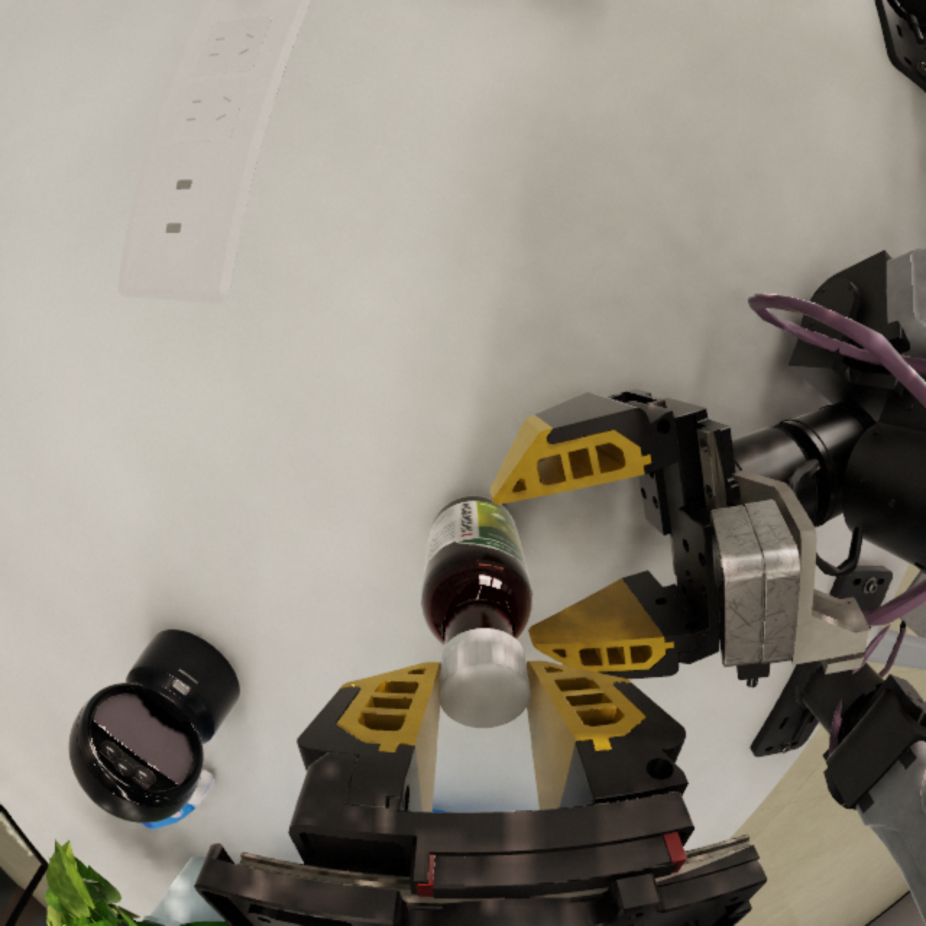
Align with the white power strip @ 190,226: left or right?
left

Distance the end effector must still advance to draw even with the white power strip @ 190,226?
approximately 0.122 metres

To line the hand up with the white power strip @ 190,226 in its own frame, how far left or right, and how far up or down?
left by 0.163 metres, then up by 0.181 metres

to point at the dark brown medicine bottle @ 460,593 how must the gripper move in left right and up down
left by 0.008 metres, then up by 0.014 metres

